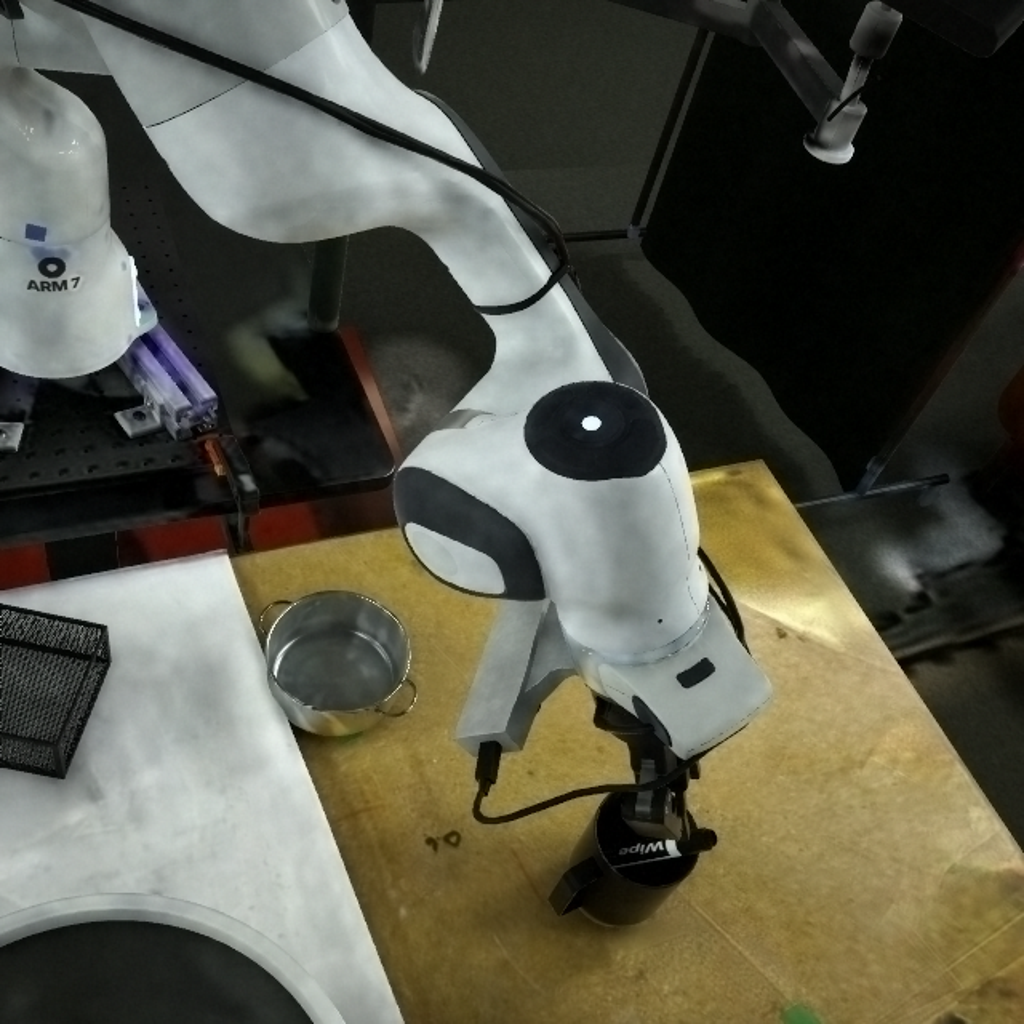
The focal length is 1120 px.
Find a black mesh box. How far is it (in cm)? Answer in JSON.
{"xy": [58, 762], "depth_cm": 84.9}
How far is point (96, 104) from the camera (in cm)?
142.2
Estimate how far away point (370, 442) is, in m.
1.156
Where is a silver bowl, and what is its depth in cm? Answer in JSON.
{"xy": [327, 669], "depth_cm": 98.3}
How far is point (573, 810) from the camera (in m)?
0.949
